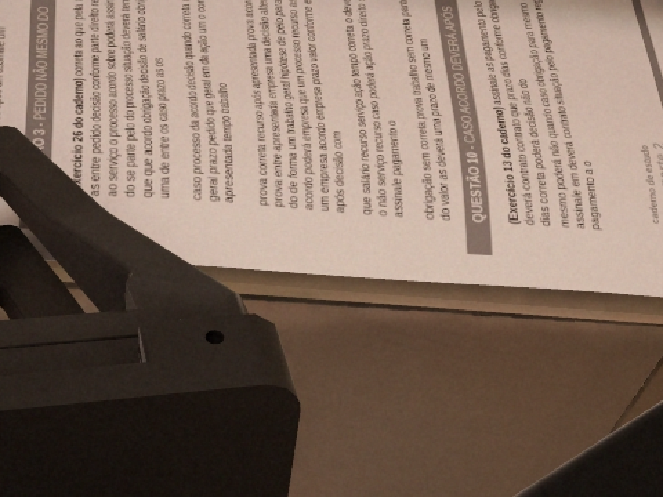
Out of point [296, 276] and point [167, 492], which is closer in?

Point [167, 492]

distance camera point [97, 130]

14.6 in

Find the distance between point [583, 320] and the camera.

15.8 in

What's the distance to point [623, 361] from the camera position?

16.4 in

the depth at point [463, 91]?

15.5 in

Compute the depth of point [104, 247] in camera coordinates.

11.2 in

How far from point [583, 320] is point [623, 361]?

0.9 in

